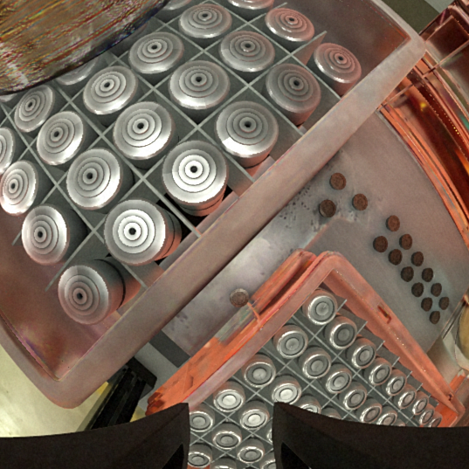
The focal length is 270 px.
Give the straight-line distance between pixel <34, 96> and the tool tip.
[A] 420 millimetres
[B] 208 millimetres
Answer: B
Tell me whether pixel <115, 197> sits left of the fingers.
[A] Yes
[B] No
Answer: A
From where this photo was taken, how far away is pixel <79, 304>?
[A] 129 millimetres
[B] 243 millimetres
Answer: A
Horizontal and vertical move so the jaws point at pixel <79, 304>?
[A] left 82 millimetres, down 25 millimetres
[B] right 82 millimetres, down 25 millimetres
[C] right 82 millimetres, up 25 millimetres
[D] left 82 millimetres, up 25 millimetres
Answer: D
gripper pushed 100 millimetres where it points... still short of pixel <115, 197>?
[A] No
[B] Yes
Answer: A
